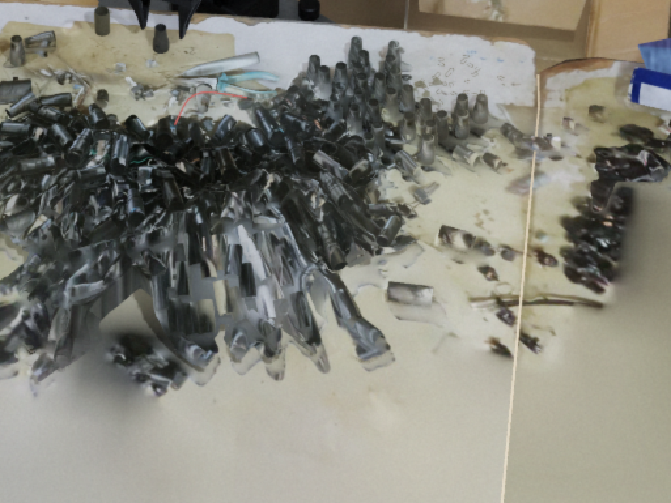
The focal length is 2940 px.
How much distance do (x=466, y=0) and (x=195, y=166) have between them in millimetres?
896

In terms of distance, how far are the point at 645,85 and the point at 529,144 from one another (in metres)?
0.204

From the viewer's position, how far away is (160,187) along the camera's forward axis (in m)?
4.169

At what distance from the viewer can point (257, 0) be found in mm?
5280

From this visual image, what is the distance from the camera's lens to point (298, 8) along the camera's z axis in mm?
5354

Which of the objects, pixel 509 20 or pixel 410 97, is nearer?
pixel 410 97

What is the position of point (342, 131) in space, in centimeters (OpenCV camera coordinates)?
(1.0, -17.8, 433.3)

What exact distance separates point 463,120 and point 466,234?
0.716 ft

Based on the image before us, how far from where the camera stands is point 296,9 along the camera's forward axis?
538.4cm

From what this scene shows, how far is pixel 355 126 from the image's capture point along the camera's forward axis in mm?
4343

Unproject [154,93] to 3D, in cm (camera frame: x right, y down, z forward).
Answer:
(-27.0, -23.6, 439.4)

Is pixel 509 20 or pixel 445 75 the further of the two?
pixel 509 20

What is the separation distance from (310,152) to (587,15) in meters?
0.919

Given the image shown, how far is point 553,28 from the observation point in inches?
192.89

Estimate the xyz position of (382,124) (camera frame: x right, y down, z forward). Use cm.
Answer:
(6.9, -18.6, 430.7)

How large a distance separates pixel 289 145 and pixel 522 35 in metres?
0.962

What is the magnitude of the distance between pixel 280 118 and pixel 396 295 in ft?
1.233

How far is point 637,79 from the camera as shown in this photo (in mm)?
4379

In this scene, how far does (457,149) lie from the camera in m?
4.312

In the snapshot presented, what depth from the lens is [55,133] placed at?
4283 mm

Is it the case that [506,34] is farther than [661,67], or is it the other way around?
[506,34]
